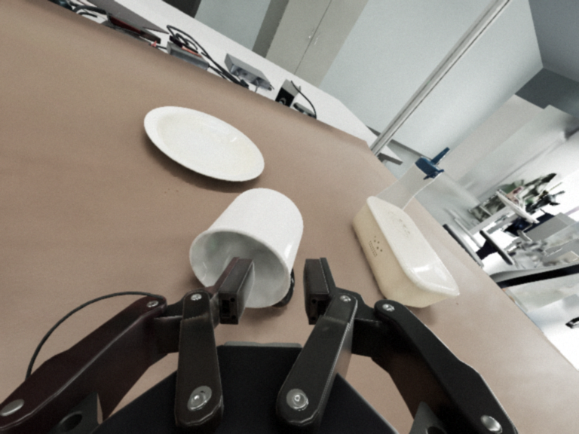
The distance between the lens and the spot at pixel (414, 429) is 7 centimetres.
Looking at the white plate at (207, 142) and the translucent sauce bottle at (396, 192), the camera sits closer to the white plate.
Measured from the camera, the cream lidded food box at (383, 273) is 36 centimetres away.
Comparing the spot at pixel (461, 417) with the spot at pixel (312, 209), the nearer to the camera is the spot at pixel (461, 417).
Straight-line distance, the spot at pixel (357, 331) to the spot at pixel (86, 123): 38 centimetres.
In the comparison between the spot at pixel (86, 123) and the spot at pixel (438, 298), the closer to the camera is the spot at pixel (86, 123).
